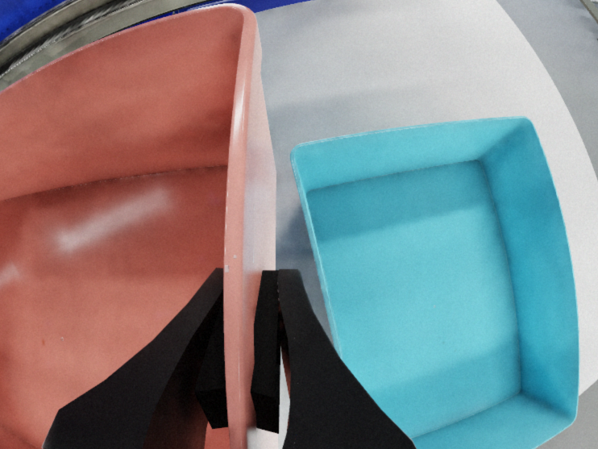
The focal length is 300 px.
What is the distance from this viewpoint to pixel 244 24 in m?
0.065

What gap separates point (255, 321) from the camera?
7.4 centimetres

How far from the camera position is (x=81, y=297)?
155 millimetres

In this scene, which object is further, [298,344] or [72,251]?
[72,251]

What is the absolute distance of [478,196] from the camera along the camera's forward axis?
0.307 metres

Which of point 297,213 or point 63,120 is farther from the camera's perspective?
point 297,213

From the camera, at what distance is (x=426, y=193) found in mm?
309

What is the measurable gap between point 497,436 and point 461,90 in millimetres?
415

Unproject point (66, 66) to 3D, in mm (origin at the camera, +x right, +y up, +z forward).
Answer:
(-84, 59, 76)

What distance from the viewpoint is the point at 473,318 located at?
284mm

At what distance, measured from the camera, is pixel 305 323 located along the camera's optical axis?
0.069 m

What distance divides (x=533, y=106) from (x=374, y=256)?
1.135 ft

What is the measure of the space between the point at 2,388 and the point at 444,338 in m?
0.446

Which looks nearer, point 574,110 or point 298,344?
point 298,344

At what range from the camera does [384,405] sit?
273 mm

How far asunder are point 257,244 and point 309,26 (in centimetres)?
39.0

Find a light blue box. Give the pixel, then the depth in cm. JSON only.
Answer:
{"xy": [445, 213], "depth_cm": 30.5}

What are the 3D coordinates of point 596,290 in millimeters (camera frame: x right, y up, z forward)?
(443, -86, 282)
